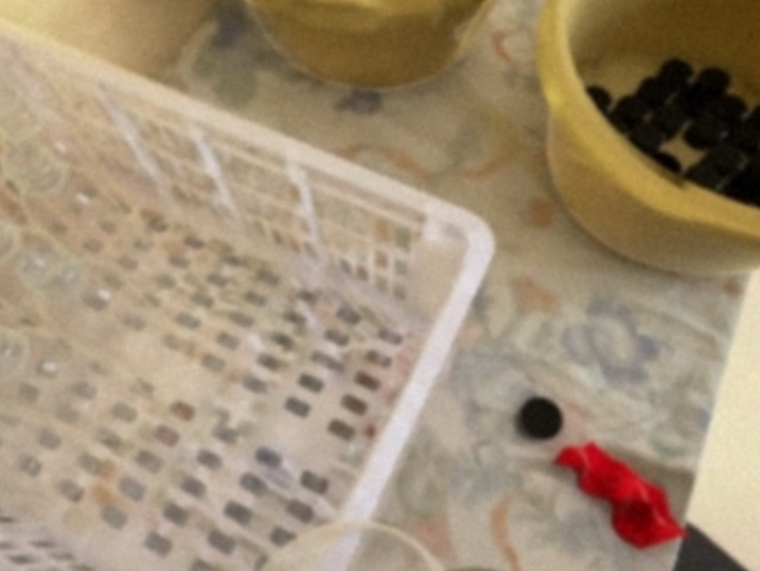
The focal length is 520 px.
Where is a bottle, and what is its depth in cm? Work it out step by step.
Location: (48, 389)
Edges: (34, 419), (60, 334)
Span in pixels = sqrt((60 - 34)**2 + (419 - 334)**2) = 89 px
Physical span ~ 5.4 cm
Distance = focal length * physical span / span in pixels = 520 * 5.4 / 89 = 31.6 cm
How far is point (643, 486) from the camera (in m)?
0.409
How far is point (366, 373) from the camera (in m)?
0.451
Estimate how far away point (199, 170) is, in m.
0.430
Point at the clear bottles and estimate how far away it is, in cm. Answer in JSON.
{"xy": [55, 470], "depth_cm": 36.4}
